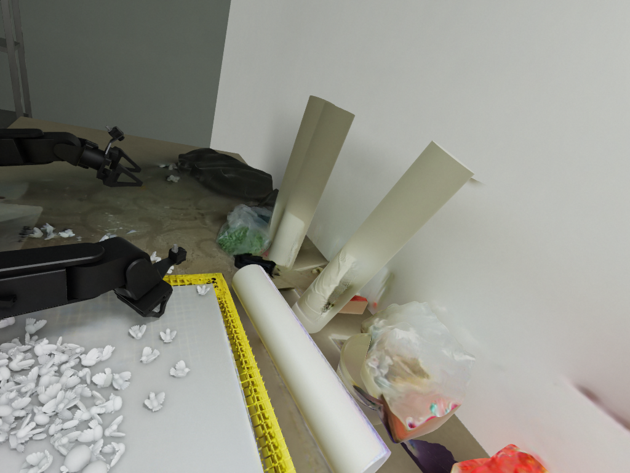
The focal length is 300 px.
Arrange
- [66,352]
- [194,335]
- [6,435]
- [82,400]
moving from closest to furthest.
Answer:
[6,435], [82,400], [66,352], [194,335]

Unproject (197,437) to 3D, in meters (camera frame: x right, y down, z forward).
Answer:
(-0.186, 0.317, 0.466)

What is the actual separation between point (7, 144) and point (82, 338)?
1.678 feet

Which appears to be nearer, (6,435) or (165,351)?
(6,435)

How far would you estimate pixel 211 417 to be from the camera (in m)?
0.50

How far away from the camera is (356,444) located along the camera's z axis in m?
0.48

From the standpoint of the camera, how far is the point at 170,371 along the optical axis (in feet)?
1.76

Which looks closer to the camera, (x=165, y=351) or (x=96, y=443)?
(x=96, y=443)

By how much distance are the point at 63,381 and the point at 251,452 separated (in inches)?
12.44

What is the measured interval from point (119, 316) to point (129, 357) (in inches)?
4.18

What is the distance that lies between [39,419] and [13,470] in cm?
5.5

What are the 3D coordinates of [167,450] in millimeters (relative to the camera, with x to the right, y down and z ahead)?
(-221, 320, 441)

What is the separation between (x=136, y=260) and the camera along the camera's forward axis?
47.9cm

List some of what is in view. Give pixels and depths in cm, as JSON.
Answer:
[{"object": "paper roll", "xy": [346, 424], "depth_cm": 50.1}]

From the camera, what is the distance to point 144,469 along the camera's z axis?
41.5 centimetres

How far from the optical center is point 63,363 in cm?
50.5

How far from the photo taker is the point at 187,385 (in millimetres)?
532

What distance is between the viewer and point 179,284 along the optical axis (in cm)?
73.7
